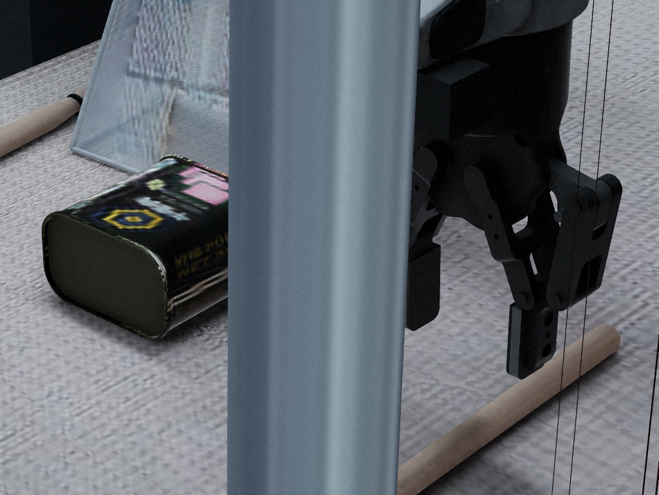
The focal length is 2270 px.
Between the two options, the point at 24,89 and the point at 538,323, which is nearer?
the point at 538,323

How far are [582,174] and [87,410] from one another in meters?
0.277

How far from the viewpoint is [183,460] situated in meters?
1.045

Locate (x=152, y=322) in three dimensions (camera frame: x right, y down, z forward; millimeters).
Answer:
(-89, 37, 1133)

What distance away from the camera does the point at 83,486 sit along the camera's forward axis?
3.366 feet

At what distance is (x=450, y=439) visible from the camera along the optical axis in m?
1.035

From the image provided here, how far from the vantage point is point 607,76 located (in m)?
1.422

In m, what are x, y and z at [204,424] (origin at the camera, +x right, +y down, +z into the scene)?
(-0.059, 0.084, 1.071)

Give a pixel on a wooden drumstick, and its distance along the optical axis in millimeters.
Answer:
(44, 121), 1332 millimeters

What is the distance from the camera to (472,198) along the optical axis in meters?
0.974

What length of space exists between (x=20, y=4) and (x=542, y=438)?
0.671 meters

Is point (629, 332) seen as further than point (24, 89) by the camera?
No

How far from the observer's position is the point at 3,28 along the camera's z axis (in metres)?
1.618

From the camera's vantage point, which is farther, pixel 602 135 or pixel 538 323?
pixel 602 135

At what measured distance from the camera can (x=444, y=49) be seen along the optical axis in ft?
2.912

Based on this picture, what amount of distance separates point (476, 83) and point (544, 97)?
0.207ft

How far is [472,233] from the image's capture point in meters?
1.240
